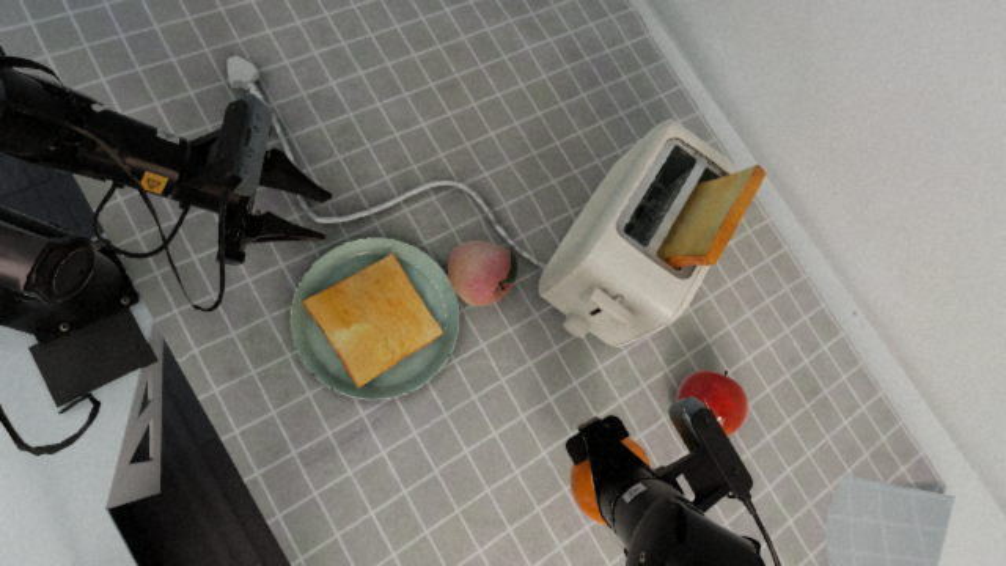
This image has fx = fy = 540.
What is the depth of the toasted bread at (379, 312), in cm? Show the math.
Physical size ~ 10.8 cm
Endpoints: (331, 344), (414, 290)
Size in the image = sqrt((414 - 331)**2 + (344 - 290)**2) = 99 px
Distance = focal length * physical size / size in the image = 540 * 10.8 / 99 = 58.9 cm
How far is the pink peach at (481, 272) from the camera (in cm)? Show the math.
Physical size ~ 8.0 cm
Endpoints: (448, 272), (518, 272)
Size in the image = 518 - 448 = 70 px
Distance = focal length * physical size / size in the image = 540 * 8.0 / 70 = 61.7 cm
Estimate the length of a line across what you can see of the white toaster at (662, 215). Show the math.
Physical size ~ 25.2 cm
Endpoints: (581, 337), (709, 146)
Size in the image = sqrt((709 - 581)**2 + (337 - 146)**2) = 230 px
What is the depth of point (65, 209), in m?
1.264
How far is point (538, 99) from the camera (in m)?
0.756
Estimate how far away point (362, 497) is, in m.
0.577
